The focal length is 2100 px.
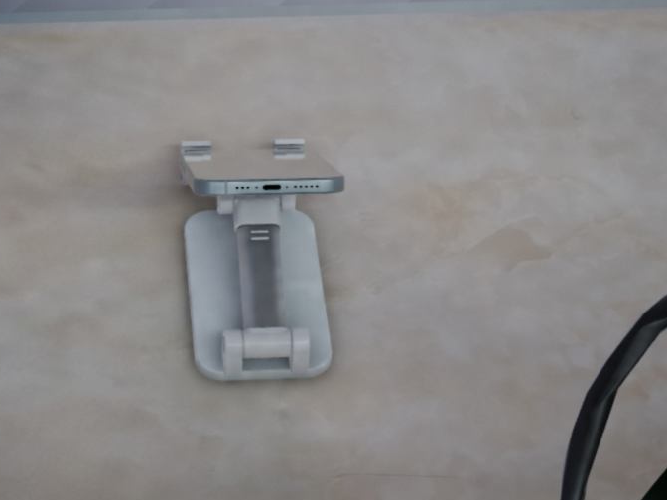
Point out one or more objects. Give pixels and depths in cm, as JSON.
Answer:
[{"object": "folding stand", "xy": [279, 274], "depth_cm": 102.5}, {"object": "silver phone", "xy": [256, 178], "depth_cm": 97.2}]

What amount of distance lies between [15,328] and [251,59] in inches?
9.43

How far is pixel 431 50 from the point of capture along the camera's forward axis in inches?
47.40

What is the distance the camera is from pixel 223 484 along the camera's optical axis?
38.44 inches

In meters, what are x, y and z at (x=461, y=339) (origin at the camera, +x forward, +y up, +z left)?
(1.051, -0.045, -0.064)

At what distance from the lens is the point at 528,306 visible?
42.14 inches

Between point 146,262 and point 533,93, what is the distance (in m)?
0.256

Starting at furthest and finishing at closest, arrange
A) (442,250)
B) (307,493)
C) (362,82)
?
(362,82) > (442,250) > (307,493)

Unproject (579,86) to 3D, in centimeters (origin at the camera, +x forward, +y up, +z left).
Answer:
(119.2, 9.3, -14.0)

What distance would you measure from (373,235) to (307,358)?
10.8 centimetres

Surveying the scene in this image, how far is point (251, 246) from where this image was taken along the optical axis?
3.375ft

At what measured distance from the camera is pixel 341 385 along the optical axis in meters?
1.024

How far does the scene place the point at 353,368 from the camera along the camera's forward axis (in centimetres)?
103.2

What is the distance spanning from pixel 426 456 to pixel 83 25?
354 millimetres

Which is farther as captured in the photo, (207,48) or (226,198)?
(207,48)

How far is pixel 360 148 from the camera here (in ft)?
3.747

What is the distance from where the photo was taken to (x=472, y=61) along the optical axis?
1.200 meters

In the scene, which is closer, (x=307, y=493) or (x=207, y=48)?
(x=307, y=493)
